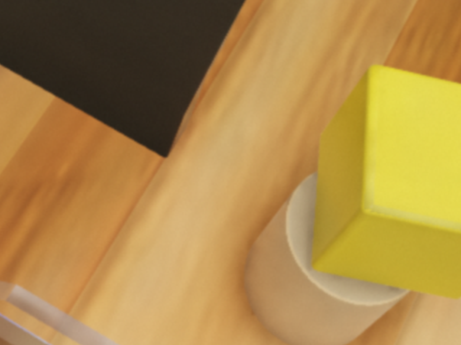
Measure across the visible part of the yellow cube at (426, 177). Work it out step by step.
True size ≈ 3.9 cm
Edges: (404, 288), (446, 80)
Size in pixels = √((446 - 404)² + (288 - 80)²) = 212 px
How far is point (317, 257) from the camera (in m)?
0.22
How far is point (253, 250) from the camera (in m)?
0.25
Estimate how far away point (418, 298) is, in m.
0.26
